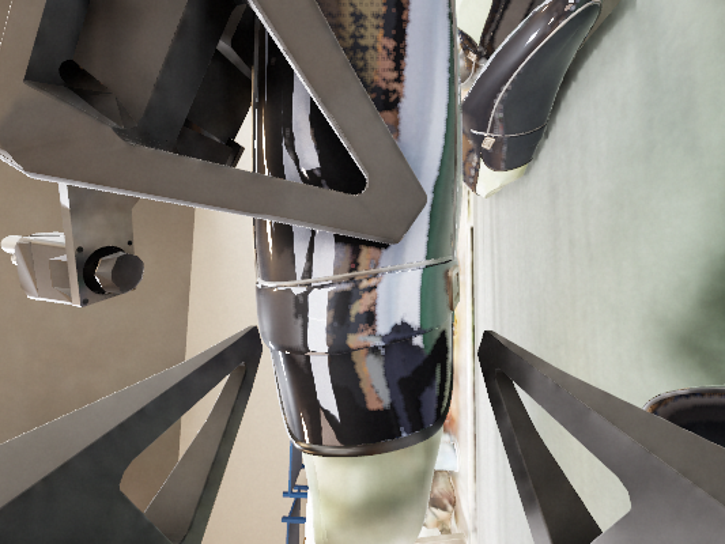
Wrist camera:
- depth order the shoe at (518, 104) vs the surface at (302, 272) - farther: shoe at (518, 104)
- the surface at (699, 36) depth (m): 0.167
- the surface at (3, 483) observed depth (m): 0.038
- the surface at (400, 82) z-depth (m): 0.073
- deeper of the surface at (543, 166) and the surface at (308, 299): surface at (543, 166)
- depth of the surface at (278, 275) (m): 0.070
